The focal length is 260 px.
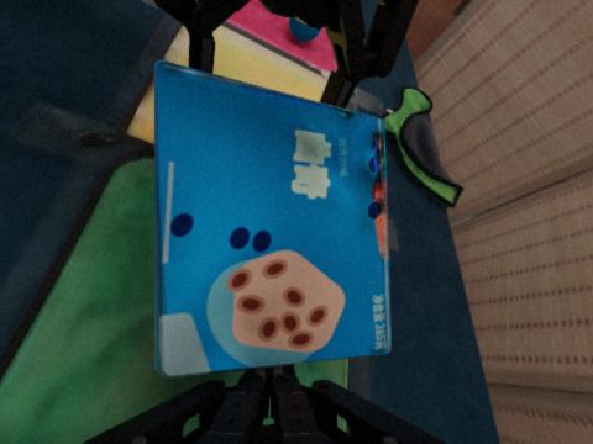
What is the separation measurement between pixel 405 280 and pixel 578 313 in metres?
0.43

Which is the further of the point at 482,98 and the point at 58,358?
the point at 482,98

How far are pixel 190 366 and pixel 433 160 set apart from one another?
0.52 m

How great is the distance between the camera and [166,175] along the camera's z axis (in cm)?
12.3

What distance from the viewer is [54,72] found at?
26.0cm

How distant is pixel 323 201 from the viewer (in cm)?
16.2

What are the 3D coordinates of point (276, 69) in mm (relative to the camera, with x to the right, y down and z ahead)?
(-36, -251, 430)

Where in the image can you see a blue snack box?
(267, 211)

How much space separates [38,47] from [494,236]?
40.36 inches

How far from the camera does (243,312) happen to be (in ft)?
0.44

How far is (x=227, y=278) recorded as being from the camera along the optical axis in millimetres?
131

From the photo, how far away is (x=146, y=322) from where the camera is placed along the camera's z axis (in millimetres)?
208

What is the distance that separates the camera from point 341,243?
16.5cm

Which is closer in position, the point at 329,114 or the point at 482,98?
the point at 329,114

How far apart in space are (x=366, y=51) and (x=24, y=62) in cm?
33.8

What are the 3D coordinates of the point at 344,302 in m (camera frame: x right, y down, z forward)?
(0.028, 0.049, 0.160)

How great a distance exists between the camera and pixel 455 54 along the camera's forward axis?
0.77m

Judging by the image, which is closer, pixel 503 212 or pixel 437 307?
pixel 437 307
